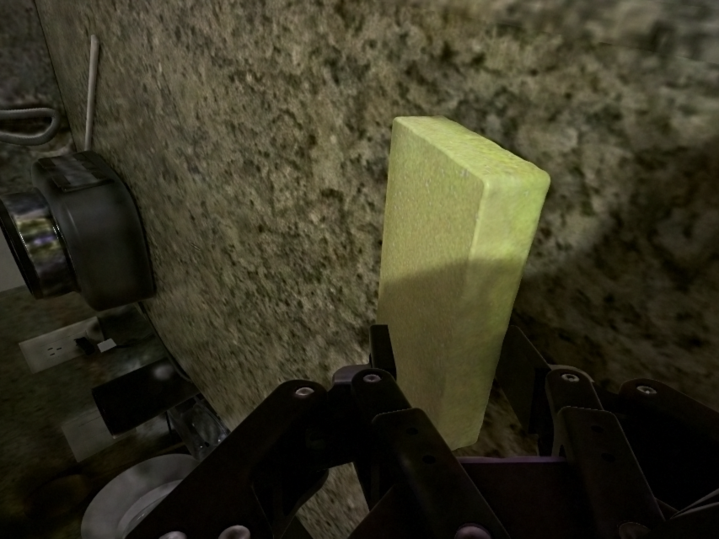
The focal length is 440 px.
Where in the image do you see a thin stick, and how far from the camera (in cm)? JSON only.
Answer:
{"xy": [92, 92], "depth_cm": 49.7}

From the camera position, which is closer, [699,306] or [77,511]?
[699,306]

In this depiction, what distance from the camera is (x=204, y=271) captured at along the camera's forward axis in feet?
1.43

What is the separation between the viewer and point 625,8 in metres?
0.12

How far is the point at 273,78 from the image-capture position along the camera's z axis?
0.25m

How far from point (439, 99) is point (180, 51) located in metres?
0.23

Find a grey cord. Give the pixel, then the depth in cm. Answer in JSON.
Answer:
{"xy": [56, 125], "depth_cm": 62.2}

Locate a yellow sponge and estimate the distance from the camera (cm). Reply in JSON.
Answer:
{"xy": [481, 225], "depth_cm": 12.0}

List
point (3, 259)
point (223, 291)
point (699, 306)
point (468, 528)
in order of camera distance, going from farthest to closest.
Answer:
point (3, 259), point (223, 291), point (699, 306), point (468, 528)

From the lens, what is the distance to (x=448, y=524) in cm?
6.9

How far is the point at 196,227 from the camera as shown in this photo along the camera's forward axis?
1.348ft

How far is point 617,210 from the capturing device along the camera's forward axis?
13.4 centimetres

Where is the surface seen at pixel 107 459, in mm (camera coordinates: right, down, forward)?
(-538, 407, 978)

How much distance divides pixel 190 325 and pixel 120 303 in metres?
0.11

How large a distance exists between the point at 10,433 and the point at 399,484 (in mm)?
980

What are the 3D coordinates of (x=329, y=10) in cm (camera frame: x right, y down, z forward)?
(-1.3, -11.6, 19.9)

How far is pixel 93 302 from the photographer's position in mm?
552

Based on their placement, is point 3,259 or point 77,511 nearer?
point 3,259

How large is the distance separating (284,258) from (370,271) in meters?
0.09

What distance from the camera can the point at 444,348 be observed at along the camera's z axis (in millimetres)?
148
